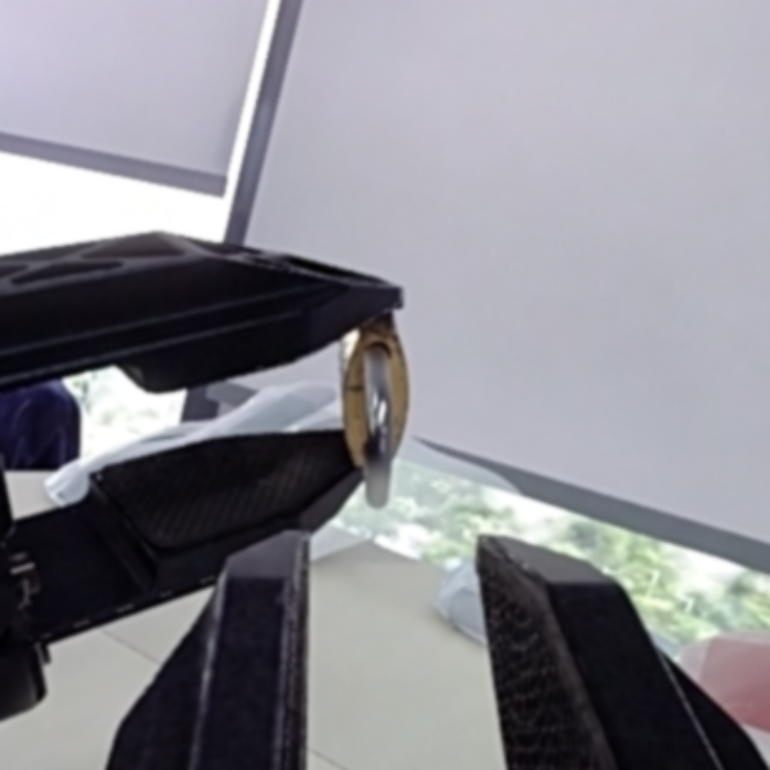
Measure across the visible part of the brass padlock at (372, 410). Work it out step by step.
True size ≈ 1.1 cm
Endpoints: (342, 412), (408, 408)
Size in the image = √((408 - 342)² + (412 - 408)²) = 66 px
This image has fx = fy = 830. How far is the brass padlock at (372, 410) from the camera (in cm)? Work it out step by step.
Depth = focal length · true size / size in the image = 830 · 1.1 / 66 = 13.8 cm
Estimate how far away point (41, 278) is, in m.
0.11
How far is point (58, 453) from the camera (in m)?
1.12
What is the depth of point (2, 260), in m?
0.11
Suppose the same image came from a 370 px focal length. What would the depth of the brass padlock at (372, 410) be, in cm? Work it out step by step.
Depth = focal length · true size / size in the image = 370 · 1.1 / 66 = 6.2 cm
